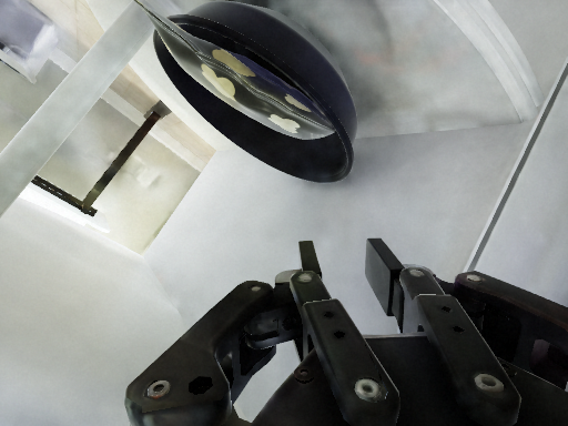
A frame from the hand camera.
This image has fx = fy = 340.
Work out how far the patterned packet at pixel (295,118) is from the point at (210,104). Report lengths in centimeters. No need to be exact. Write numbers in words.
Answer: twenty centimetres
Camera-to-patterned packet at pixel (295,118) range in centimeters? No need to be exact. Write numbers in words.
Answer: seventeen centimetres
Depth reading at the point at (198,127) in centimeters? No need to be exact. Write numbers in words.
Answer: fifty-nine centimetres
